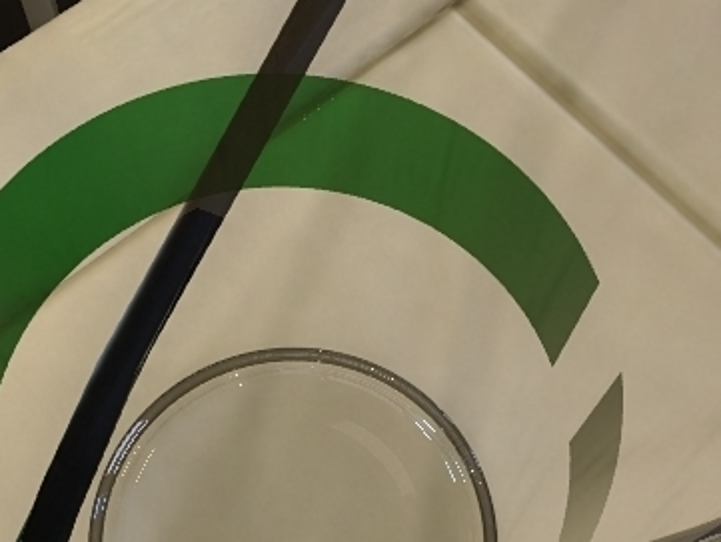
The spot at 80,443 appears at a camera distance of 5.3 inches.
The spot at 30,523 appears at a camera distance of 5.1 inches.
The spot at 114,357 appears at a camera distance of 5.5 inches.
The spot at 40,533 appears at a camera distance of 5.0 inches.
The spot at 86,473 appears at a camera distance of 5.2 inches.
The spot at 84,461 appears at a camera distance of 5.3 inches.
